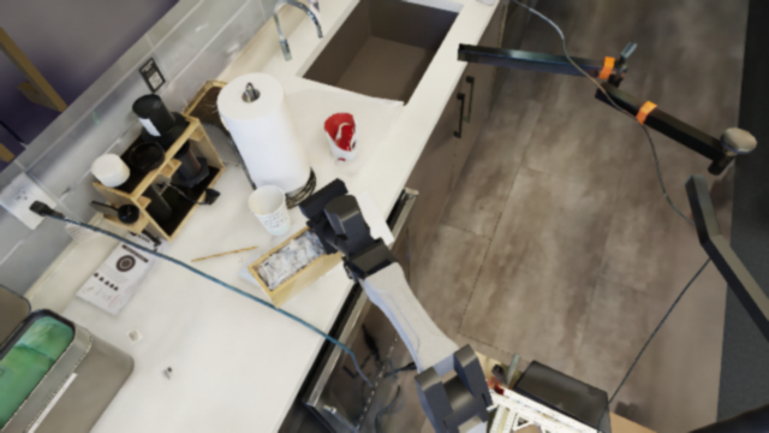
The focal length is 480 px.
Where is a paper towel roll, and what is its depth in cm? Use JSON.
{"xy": [264, 142], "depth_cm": 105.0}
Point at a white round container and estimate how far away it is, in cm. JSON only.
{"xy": [102, 166], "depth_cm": 104.8}
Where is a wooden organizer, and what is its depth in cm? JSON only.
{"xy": [132, 219], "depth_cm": 106.0}
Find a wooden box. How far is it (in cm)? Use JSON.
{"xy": [323, 265], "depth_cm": 100.7}
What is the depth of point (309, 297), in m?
1.11
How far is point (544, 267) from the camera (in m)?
2.06
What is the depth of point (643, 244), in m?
2.09
